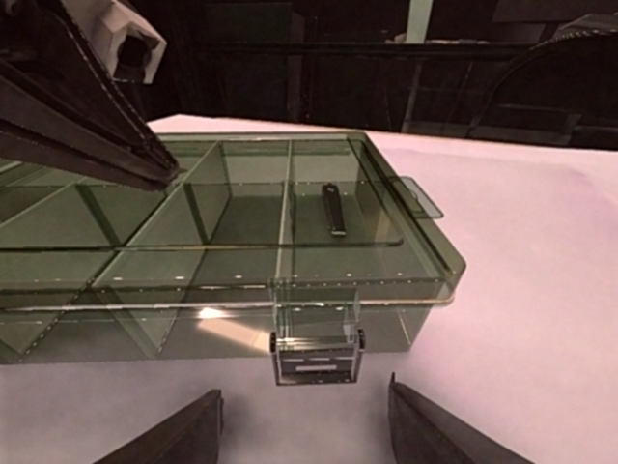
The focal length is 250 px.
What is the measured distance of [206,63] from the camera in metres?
1.36

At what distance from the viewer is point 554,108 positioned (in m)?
0.68

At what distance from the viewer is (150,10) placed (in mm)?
1125

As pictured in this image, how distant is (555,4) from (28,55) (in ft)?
6.05

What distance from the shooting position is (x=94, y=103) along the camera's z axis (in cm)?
9.8

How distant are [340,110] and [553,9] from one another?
1.08 metres

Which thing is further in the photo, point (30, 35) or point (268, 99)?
point (268, 99)

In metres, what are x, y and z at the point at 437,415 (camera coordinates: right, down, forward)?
(0.026, 0.037, 0.051)

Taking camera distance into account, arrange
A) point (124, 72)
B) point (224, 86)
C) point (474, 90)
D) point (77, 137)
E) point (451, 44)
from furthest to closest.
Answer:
1. point (474, 90)
2. point (224, 86)
3. point (451, 44)
4. point (124, 72)
5. point (77, 137)

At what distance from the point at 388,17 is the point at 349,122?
59.8cm

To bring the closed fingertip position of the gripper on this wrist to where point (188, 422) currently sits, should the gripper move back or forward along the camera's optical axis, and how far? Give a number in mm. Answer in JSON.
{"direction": "back", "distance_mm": 21}

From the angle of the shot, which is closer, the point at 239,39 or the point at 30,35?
the point at 30,35

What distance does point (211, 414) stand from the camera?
0.200ft

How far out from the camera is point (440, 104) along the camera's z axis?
5.324 feet

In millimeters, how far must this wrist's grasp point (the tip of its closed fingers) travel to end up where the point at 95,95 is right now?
133

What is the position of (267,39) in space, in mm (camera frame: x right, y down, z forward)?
(-198, -929, 1208)

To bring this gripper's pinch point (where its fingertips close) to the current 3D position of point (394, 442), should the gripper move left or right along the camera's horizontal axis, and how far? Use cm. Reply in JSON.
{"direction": "right", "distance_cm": 2.3}

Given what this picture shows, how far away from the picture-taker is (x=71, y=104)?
0.10 meters

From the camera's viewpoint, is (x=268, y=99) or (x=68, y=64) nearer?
(x=68, y=64)

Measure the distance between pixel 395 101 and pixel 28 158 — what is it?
1.95 meters

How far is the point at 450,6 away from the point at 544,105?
1.12 m

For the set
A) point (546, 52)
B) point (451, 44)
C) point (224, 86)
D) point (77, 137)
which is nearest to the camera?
point (77, 137)

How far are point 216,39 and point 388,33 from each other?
1006 mm

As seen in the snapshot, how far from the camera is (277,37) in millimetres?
1190

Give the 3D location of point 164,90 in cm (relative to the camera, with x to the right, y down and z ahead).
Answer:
(-75.3, -73.8, 130.7)

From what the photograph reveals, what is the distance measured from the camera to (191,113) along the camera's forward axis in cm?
120.8

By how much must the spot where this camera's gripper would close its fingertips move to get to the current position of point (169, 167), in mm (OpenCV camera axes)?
(-56, -76, 30)
